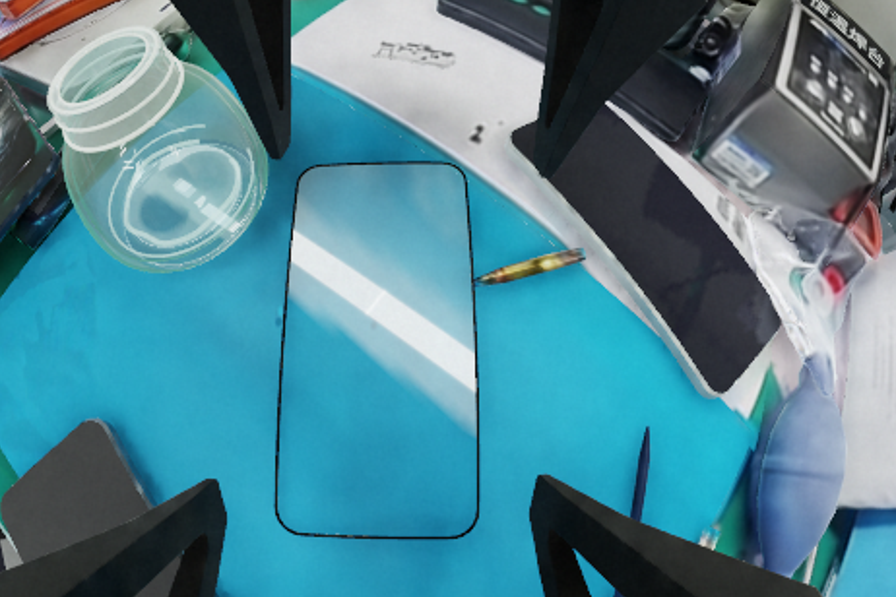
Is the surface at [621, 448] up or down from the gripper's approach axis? Down.
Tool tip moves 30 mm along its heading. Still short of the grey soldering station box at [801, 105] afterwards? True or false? True.
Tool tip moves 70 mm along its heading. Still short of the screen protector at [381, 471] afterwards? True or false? False.
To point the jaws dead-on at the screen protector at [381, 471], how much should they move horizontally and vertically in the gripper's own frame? Right 1 mm / down 20 mm.
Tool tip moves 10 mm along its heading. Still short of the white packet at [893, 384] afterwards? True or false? True.
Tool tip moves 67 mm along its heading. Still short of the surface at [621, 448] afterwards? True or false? False.
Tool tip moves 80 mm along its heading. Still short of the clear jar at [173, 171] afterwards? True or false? False.
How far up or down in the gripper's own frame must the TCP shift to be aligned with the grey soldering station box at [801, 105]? Up 132 mm.
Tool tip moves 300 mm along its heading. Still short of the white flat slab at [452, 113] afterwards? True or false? False.
